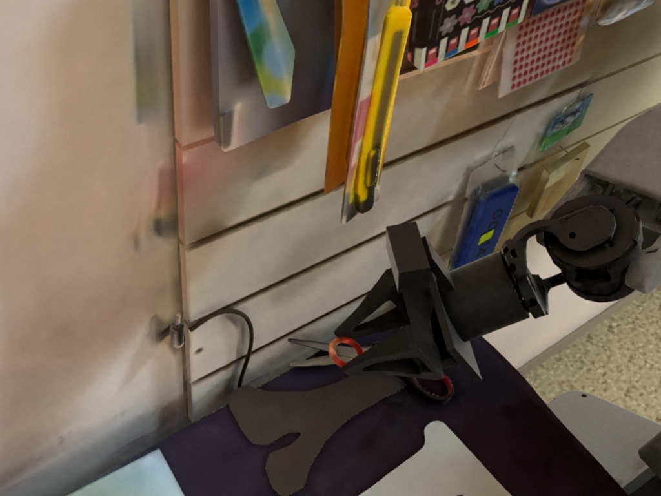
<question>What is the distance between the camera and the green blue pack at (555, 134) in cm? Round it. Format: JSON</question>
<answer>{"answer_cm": 73}</answer>
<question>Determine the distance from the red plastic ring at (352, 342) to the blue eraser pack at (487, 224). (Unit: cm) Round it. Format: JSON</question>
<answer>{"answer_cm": 23}</answer>
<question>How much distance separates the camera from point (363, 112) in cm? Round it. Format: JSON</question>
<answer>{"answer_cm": 35}</answer>
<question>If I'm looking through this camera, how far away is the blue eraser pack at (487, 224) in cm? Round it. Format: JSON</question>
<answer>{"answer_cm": 71}</answer>
